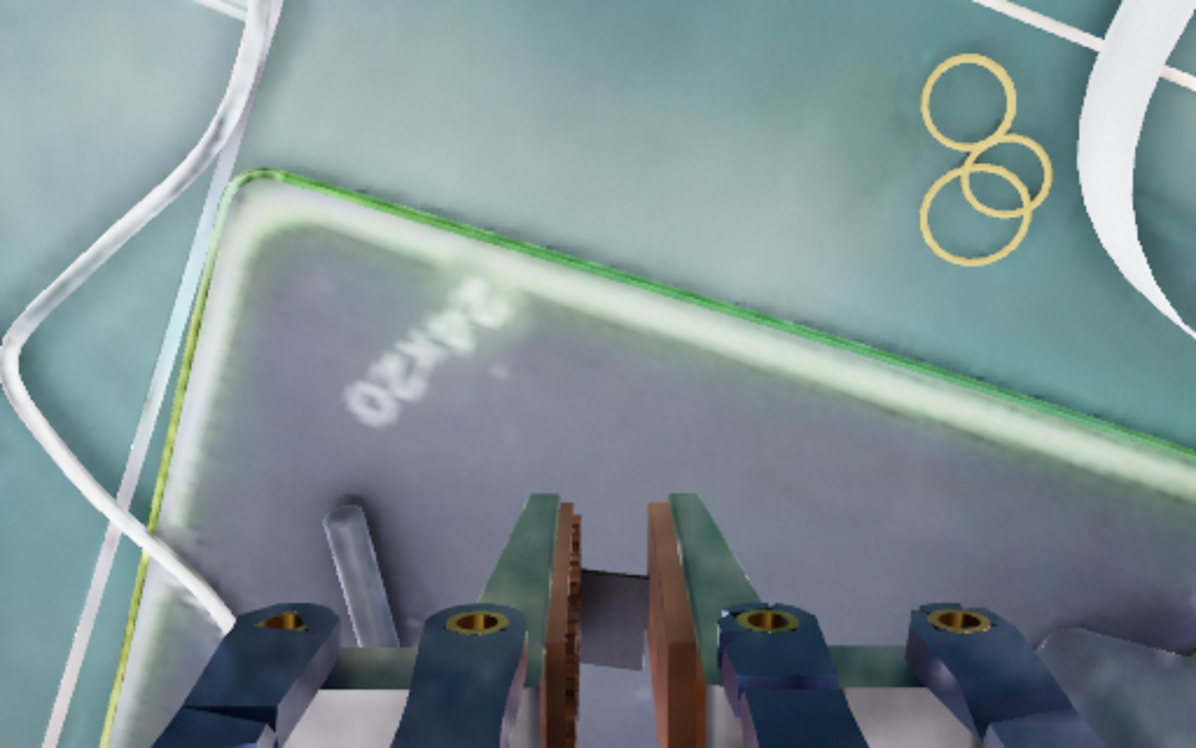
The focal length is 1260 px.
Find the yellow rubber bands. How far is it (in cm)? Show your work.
Position in the image: (1045, 188)
Edge pixels: (985, 59), (985, 264)
Size in pixels = 264 - 59 = 205 px
True size ≈ 4.2 cm
Distance = focal length * true size / size in pixels = 1260 * 4.2 / 205 = 25.8 cm
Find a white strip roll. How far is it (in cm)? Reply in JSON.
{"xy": [1136, 59], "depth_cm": 22.8}
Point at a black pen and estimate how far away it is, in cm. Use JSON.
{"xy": [360, 601], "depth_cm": 27.6}
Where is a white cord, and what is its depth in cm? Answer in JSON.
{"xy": [47, 440], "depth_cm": 26.4}
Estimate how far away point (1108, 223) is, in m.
0.245
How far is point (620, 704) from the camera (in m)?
0.301
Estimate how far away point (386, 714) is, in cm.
11.7
